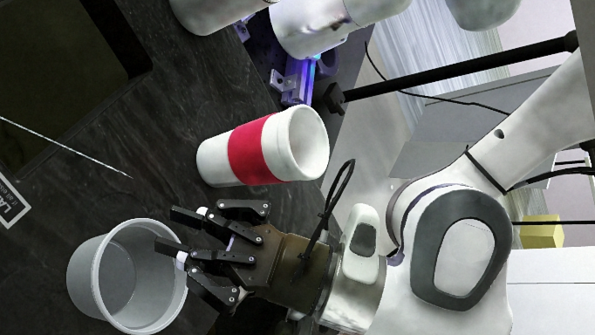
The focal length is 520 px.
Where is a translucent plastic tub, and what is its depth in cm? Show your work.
Pixel: (103, 276)
Opposite edges: (107, 233), (156, 332)
Size in pixels = sqrt((156 - 107)^2 + (332 - 233)^2) = 110 px
Real size ≈ 11.3 cm
Depth = focal length * real size / size in pixels = 520 * 11.3 / 110 = 53.4 cm
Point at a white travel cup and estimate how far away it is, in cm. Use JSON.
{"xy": [283, 147], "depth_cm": 58.3}
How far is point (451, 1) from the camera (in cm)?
79.8
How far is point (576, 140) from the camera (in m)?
0.53
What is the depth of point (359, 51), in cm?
133.5
